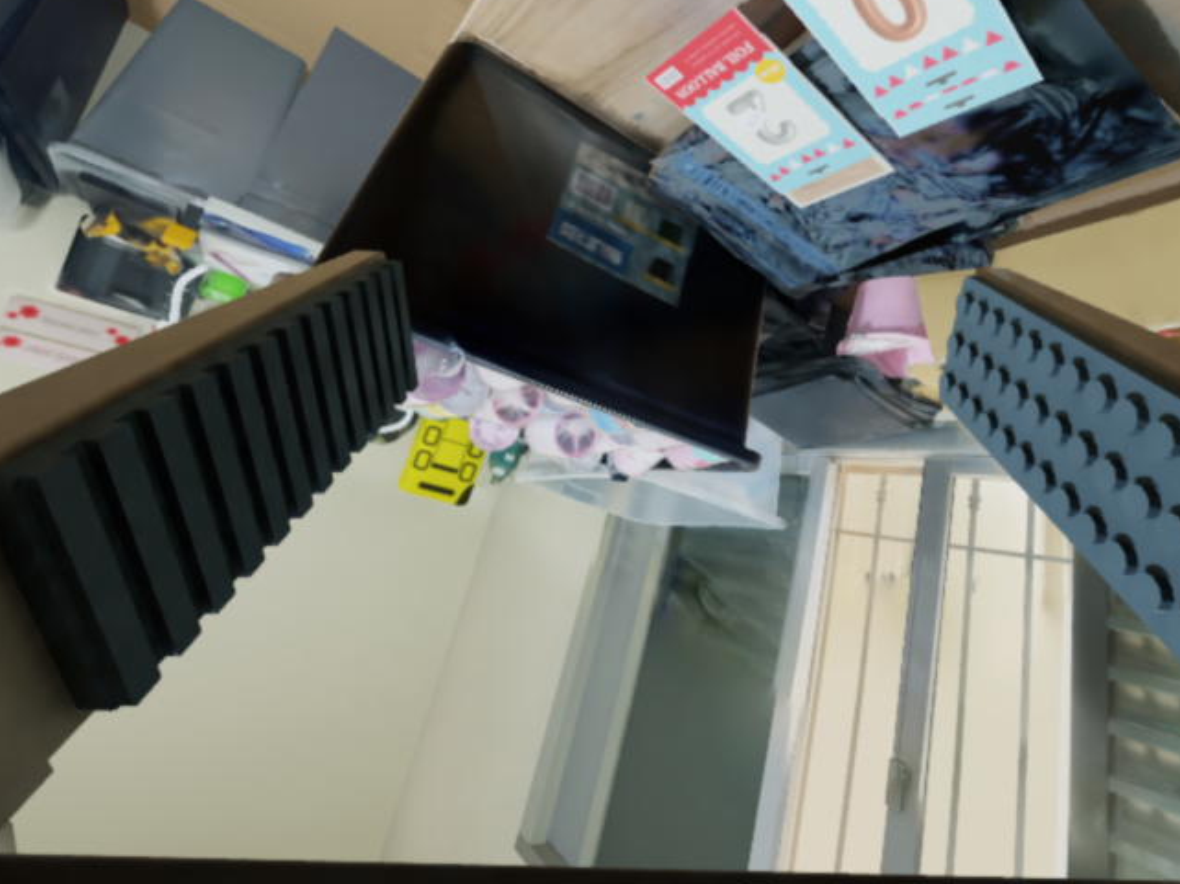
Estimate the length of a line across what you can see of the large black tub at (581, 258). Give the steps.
True size ≈ 52.5 cm
Opposite edges: (381, 150), (753, 383)
Size in pixels = √((753 - 381)² + (383 - 150)²) = 439 px
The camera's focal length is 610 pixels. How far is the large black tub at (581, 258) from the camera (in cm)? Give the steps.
Depth = focal length · true size / size in pixels = 610 · 52.5 / 439 = 72.9 cm
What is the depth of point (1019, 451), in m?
0.069
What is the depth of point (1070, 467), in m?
0.062
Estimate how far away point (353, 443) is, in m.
0.073
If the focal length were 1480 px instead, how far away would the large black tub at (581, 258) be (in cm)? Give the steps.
Depth = focal length · true size / size in pixels = 1480 · 52.5 / 439 = 177.0 cm
